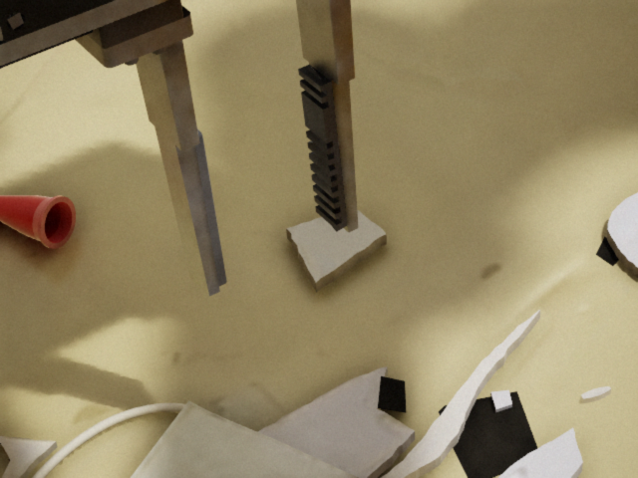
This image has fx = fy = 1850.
**Question:** The pointed foam scrap at pixel (18,457) closer than 100 cm to the lens?
a. No b. Yes
**Answer:** b

**Question:** Need depth of the small red plastic cap at pixel (31,222) from the camera.
a. 115.3 cm b. 35.2 cm c. 63.7 cm d. 208.6 cm
**Answer:** c

**Question:** From where the camera sits, does the spot at (59,90) lie nearer than the spot at (207,395)?
a. Yes b. No
**Answer:** b

**Question:** The spot at (289,348) — depth?
a. 143.8 cm b. 60.8 cm c. 39.5 cm d. 93.5 cm
**Answer:** b

**Question:** what depth is the spot at (622,129) at
a. 45.7 cm b. 99.6 cm c. 67.5 cm
**Answer:** c

**Question:** Please tell me the depth of the spot at (514,353) as seen from the camera.
a. 39.6 cm b. 139.6 cm c. 91.7 cm d. 60.2 cm
**Answer:** d

**Question:** How do the spot at (210,95) and the spot at (73,433) compare, which is closer to the camera?
a. the spot at (73,433) b. the spot at (210,95)
**Answer:** a

**Question:** In the actual world, the small red plastic cap at pixel (31,222) is how far from the pointed foam scrap at pixel (18,457)?
a. 5.6 cm b. 16.3 cm c. 9.5 cm
**Answer:** c

